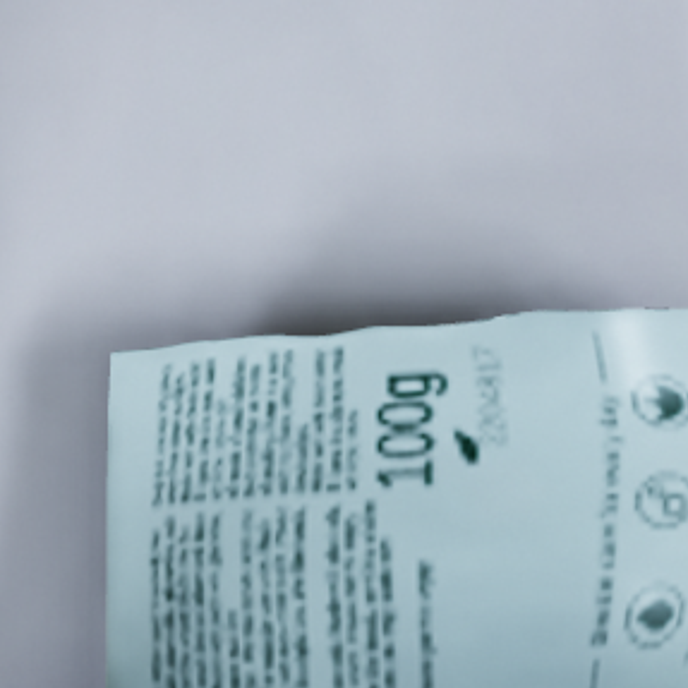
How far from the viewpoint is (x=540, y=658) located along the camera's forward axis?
87mm

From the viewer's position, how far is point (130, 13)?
145mm

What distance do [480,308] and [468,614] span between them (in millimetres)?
45

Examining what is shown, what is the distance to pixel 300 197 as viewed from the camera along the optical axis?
13.3cm

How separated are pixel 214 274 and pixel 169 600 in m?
0.048

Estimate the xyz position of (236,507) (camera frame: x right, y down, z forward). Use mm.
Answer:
(-9, 13, 95)

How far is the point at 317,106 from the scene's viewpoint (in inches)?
5.33

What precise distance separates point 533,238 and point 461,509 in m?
0.044

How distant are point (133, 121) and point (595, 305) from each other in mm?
61

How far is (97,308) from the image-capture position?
135 mm

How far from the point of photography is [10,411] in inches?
5.29

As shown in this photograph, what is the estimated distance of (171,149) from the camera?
0.138 metres

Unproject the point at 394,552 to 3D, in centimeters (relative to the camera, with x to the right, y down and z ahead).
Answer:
(0.4, 1.6, 9.0)

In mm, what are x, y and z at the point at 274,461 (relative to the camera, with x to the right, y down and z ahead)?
(-6, 10, 96)

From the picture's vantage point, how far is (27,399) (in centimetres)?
13.4

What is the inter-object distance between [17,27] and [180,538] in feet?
0.269

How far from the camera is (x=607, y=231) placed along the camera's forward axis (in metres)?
0.123
